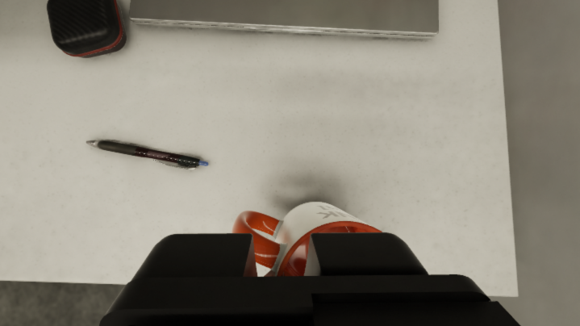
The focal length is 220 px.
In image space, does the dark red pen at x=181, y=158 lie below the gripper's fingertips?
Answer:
No
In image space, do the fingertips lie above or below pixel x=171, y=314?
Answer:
Above
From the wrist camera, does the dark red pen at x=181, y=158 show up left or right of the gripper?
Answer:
Left
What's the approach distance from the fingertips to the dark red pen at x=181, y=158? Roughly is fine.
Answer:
12 cm
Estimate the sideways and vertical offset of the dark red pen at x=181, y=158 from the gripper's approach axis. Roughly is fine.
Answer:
Left: 11 cm, up: 3 cm
